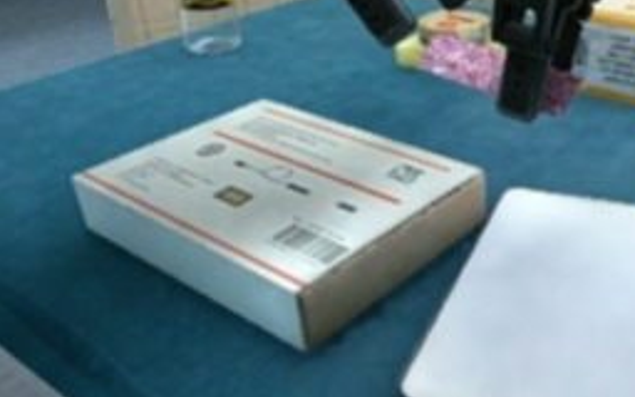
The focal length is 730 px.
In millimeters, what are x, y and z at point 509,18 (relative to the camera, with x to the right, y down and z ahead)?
(88, -82, 325)

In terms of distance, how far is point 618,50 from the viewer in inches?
24.33

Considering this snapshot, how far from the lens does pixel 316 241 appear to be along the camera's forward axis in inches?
15.89

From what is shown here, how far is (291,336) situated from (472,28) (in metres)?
0.436

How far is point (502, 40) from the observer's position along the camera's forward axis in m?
0.324

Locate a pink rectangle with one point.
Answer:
(465, 53)

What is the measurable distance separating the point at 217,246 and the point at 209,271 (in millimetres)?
20

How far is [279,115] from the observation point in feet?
1.843

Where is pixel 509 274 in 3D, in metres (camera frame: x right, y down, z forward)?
(0.112, 0.044, 0.419)

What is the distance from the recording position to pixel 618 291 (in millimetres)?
394

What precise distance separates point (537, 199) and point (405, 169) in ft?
0.323

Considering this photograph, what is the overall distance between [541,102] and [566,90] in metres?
0.016

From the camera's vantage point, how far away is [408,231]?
416mm

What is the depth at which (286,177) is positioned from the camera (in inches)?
18.61

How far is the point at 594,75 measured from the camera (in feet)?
2.109
